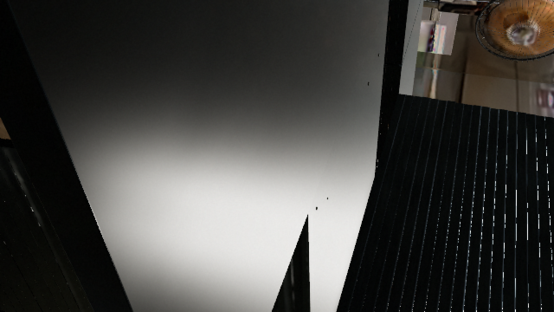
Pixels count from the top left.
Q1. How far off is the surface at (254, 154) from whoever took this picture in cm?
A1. 25.9

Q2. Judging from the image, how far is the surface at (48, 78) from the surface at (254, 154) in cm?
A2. 14.6

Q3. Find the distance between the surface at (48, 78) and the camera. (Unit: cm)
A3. 11.8

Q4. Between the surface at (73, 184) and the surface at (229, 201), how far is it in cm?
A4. 10.7

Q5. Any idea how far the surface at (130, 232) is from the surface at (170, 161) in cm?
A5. 2.7

